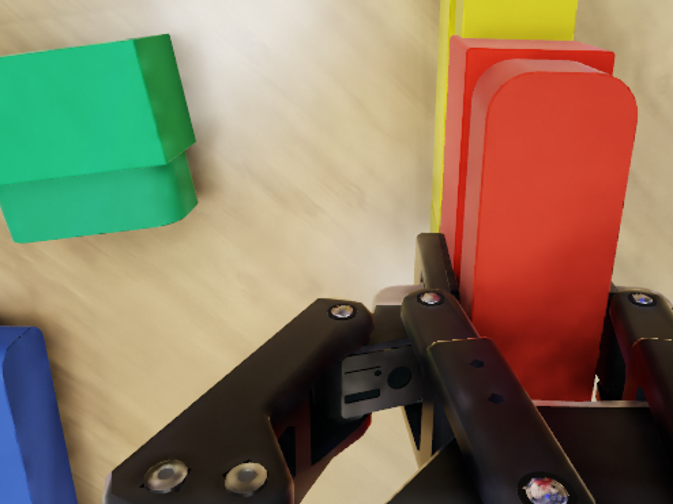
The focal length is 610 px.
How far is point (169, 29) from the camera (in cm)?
20.6
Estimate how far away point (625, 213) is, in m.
0.231
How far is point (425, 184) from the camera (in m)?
0.226
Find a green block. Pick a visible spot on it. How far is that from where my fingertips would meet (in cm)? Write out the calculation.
Where the fingertips would meet: pixel (497, 268), depth ≈ 17.3 cm
Green block: pixel (55, 173), depth ≈ 19.0 cm
Ahead = object depth - fingertip depth = 19.0 - 17.3 = 1.7 cm
Right of the fingertips ≈ -13.6 cm
Down from the fingertips ≈ -2.8 cm
Total distance = √(ahead² + right² + down²) = √(1.7² + (-13.6)² + (-2.8)²) = 14.0 cm
